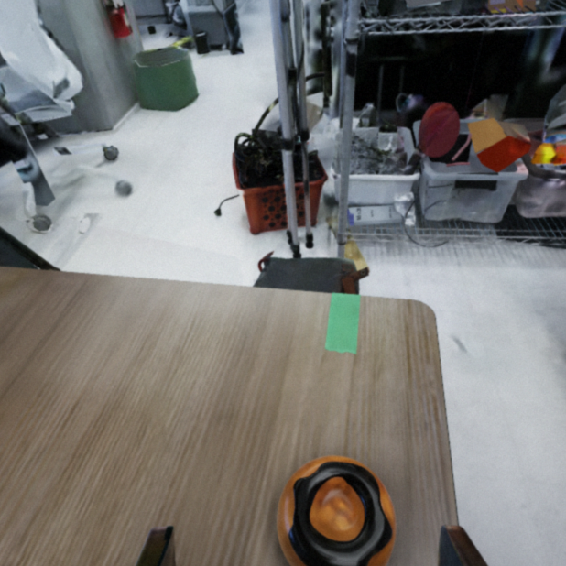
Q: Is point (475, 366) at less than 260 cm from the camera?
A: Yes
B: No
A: A
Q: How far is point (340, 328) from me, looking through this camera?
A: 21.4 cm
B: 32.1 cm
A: B
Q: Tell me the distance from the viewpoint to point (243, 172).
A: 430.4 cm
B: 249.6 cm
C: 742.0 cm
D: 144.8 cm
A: D
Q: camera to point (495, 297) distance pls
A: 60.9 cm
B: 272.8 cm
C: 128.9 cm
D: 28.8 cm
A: C
